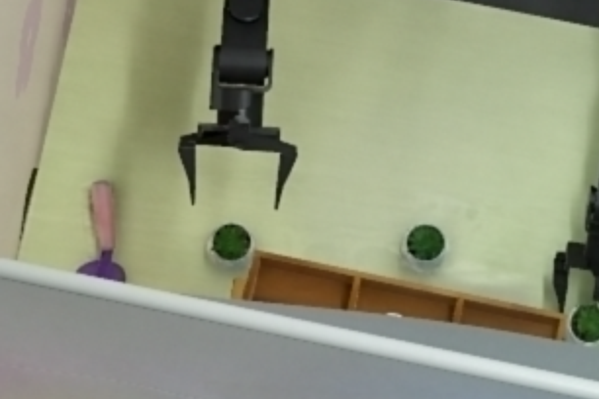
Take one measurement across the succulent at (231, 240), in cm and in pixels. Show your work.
True span ≈ 6.6 cm
Edge pixels: (231, 222), (231, 271)
Span in pixels = 271 - 222 = 49 px
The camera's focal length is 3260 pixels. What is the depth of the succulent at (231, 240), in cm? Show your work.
Depth = focal length · true span / span in pixels = 3260 · 6.6 / 49 = 439.1 cm
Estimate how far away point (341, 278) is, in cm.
400.3
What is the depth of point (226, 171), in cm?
439.0
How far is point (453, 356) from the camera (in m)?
3.39
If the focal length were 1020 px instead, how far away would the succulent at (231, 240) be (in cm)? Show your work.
Depth = focal length · true span / span in pixels = 1020 · 6.6 / 49 = 137.4 cm
